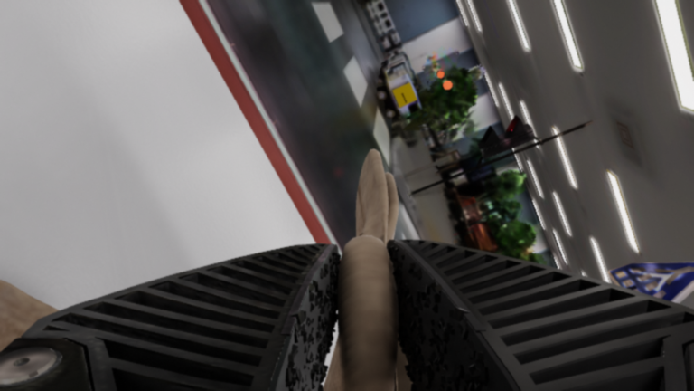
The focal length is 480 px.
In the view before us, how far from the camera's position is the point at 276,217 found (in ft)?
1.210

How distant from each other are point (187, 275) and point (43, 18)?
211mm

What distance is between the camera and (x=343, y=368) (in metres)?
0.076

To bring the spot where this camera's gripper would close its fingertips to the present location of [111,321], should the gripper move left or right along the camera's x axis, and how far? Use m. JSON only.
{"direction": "left", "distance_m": 0.028}

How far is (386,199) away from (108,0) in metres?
0.239

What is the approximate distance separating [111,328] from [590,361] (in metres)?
0.048

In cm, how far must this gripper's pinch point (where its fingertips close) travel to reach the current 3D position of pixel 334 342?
30.5

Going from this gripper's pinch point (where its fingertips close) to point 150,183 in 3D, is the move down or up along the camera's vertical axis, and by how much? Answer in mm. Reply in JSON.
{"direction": "up", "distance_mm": 21}

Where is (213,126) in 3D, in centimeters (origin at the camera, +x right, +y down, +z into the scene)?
(-9.2, -4.8, 33.2)

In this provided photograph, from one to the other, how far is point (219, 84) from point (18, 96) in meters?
0.187

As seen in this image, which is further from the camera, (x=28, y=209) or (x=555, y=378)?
(x=28, y=209)

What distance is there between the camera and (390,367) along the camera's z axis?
2.95 inches

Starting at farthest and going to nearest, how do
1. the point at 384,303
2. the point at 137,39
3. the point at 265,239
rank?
the point at 265,239, the point at 137,39, the point at 384,303

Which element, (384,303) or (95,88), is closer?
(384,303)

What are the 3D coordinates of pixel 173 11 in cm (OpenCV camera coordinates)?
(-12.4, -13.1, 34.2)

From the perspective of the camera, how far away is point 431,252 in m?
0.077

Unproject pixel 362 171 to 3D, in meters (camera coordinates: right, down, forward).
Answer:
(0.005, -0.007, 0.147)

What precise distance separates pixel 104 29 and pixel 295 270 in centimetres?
24.5

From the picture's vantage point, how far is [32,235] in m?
0.170

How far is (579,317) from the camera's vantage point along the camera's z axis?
5.2cm

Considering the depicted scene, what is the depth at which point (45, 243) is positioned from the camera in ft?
0.571

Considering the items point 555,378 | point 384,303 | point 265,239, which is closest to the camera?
point 555,378

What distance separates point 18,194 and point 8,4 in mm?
89

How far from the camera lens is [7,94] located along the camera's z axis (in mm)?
184

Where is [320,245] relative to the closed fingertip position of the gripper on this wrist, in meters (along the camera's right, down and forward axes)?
(-0.008, -0.006, -0.005)

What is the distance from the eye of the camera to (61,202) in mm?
188

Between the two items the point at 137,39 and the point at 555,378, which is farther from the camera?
the point at 137,39
